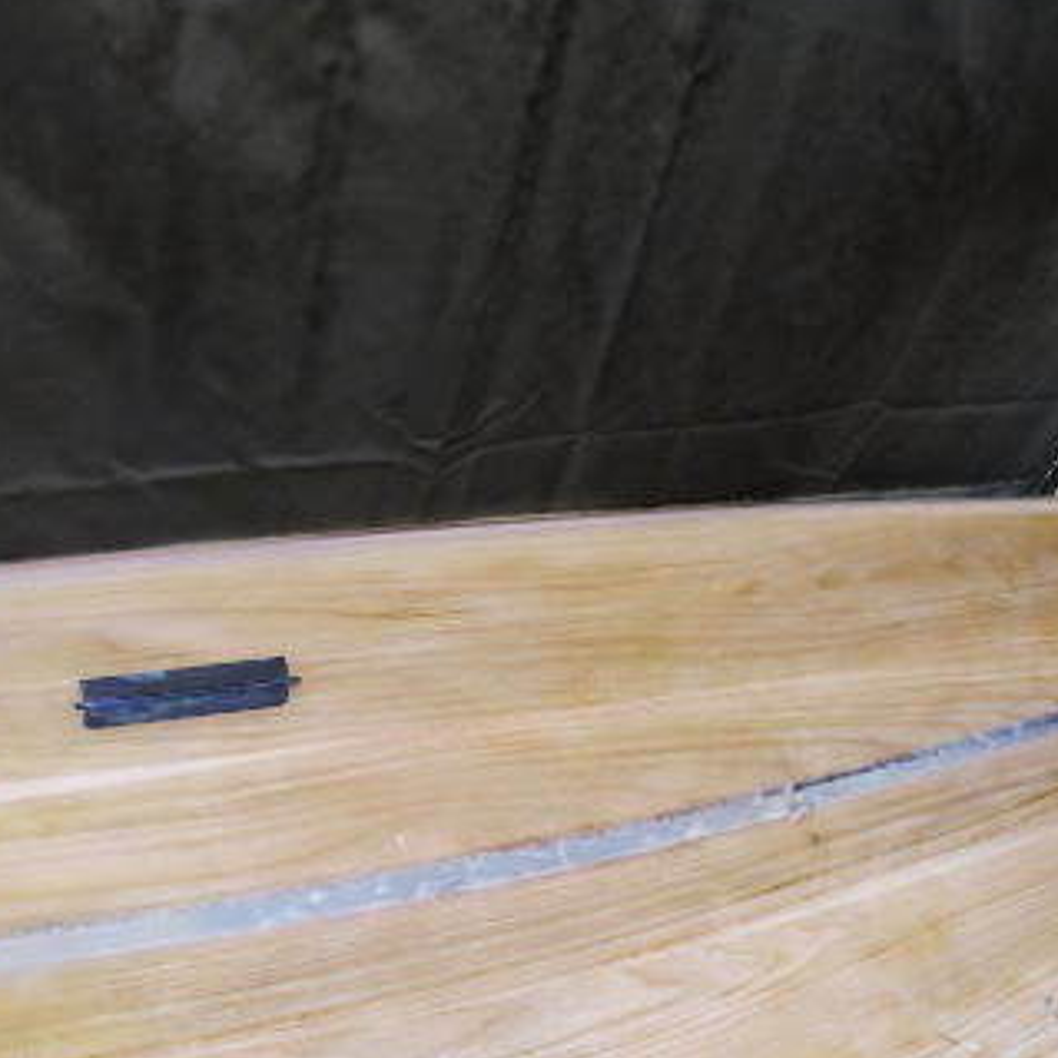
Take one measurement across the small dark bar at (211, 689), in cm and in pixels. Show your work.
Actual size ≈ 14.0 cm
Edges: (73, 705), (301, 679)
Size in the image = √((301 − 73)² + (705 − 679)²) = 229 px
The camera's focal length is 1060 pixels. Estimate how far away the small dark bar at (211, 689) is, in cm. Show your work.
Distance from the camera = focal length × actual size / size in the image = 1060 × 14.0 / 229 = 64.8 cm
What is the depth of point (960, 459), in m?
0.931
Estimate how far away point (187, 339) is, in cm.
57.4
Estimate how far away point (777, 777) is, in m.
0.695
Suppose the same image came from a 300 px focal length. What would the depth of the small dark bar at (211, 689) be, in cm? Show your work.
Distance from the camera = focal length × actual size / size in the image = 300 × 14.0 / 229 = 18.3 cm
